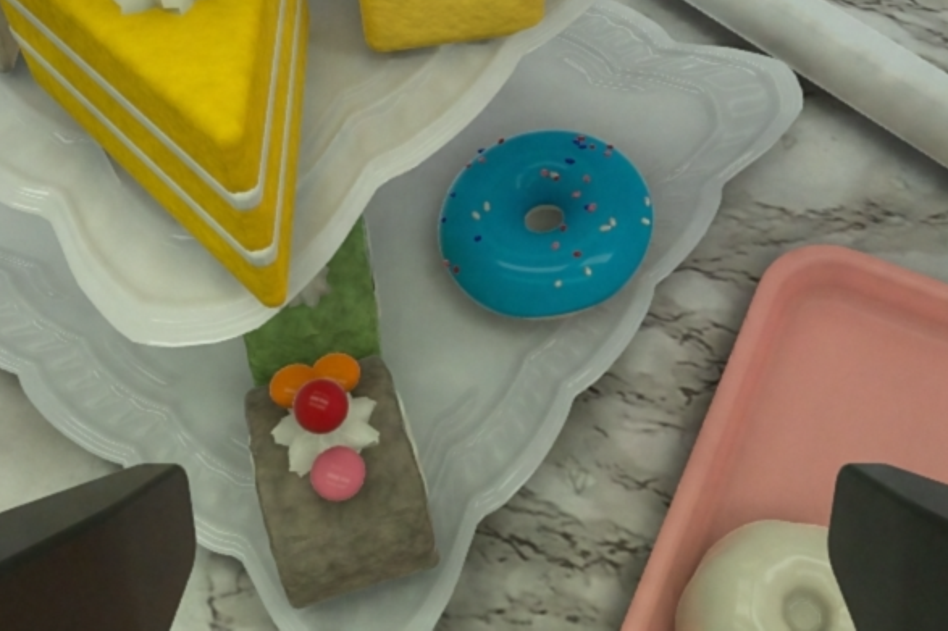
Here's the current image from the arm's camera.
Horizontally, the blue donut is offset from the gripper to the right.
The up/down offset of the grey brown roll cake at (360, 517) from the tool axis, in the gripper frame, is 0.075 metres down.
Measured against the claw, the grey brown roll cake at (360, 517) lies left.
